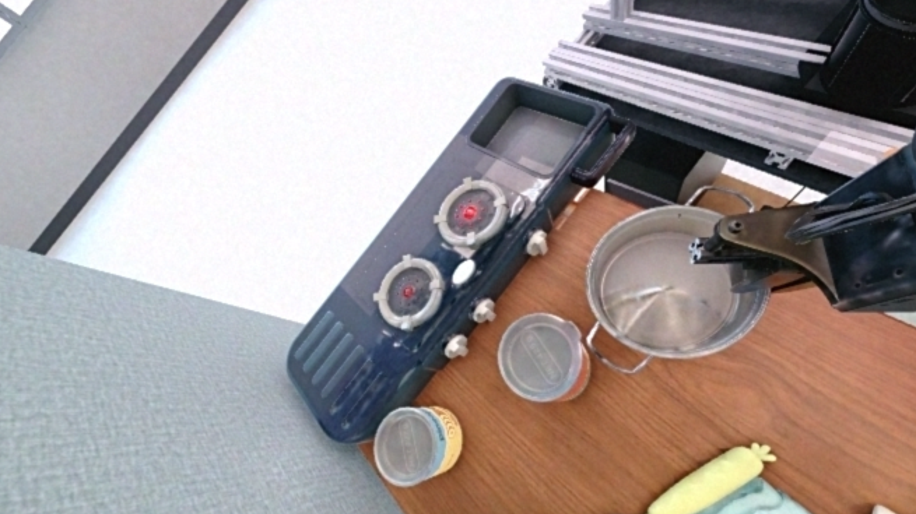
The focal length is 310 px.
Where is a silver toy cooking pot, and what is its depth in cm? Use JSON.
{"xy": [639, 271], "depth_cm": 23.2}
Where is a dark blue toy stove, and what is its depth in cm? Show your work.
Location: (506, 219)
Endpoints: (318, 424), (578, 95)
Size in the image = sqrt((578 - 318)**2 + (424 - 95)**2) = 419 px
Physical size ~ 46.7 cm
Distance = focal length * physical size / size in the image = 310 * 46.7 / 419 = 34.6 cm
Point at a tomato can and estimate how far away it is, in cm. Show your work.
Location: (536, 372)
Endpoints: (498, 357), (588, 357)
Size in the image = 588 - 498 = 90 px
Physical size ~ 7.2 cm
Distance = focal length * physical size / size in the image = 310 * 7.2 / 90 = 24.8 cm
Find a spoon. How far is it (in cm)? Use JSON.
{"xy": [694, 497], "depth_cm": 23.6}
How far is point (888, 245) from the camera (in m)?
0.103
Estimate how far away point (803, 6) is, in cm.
36.7
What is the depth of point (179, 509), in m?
0.206
